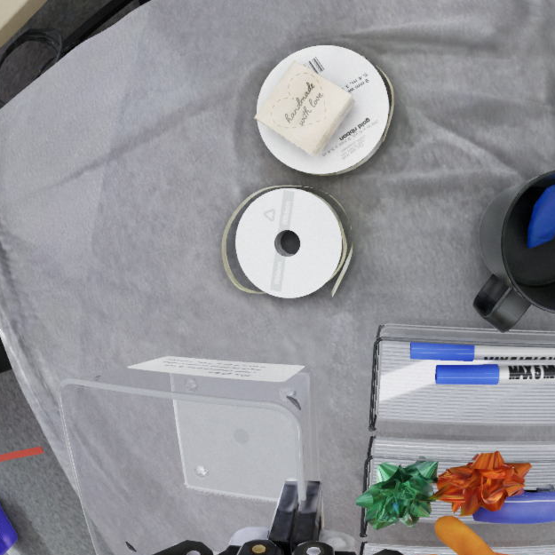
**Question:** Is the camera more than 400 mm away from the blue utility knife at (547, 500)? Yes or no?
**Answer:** no

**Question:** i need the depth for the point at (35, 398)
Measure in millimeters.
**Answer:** 465

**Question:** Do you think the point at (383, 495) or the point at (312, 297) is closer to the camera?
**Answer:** point at (383, 495)

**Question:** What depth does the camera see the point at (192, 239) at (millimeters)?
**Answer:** 389

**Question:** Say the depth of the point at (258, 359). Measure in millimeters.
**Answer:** 387

